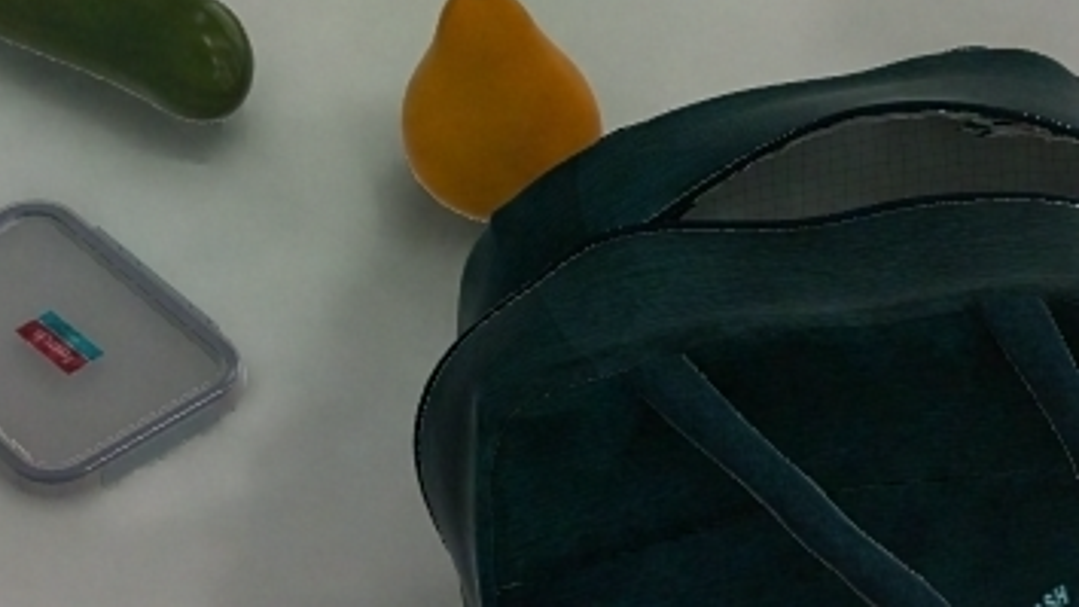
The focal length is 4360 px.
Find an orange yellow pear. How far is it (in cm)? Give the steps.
Position in the image: (458, 102)
Edges: (402, 146), (548, 37)
Size in pixels = √((548 - 402)² + (146 - 37)²) = 182 px
True size ≈ 6.2 cm
Depth = focal length · true size / size in pixels = 4360 · 6.2 / 182 = 148.5 cm
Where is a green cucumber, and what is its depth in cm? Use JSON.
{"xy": [166, 41], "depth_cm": 150.7}
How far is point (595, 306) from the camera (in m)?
1.176
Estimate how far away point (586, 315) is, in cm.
117.4
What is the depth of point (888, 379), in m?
1.172
